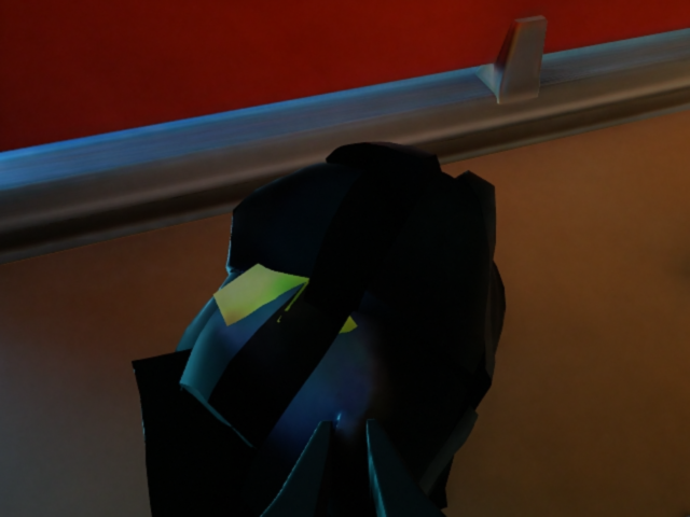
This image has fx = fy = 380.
- Is pixel (244,366) farther from the camera than pixel (648,59), or is it the other way around?
- Pixel (648,59).
- Give the depth of pixel (675,207) relative to the camera. Round it. Say it as you would aloud.
- Fifteen inches.
- Which object lies further away from the lens, pixel (315,144) or pixel (3,490)?
- Pixel (315,144).
- In the actual world, pixel (58,71) is how far from pixel (3,490)? Round it. Say it as you would aloud.
- Twelve inches.
- I'd like to know which is nearer the camera: pixel (556,238) or pixel (58,71).
- Pixel (58,71).
- Let me check the distance from pixel (244,366) to pixel (556,238). Round it. Say it as you would aloud.
- Thirteen inches.
- If you measured straight from pixel (675,207) to pixel (315,144) with a ruler, what would you get? Round it. Say it as you would aloud.
- Fifteen inches.
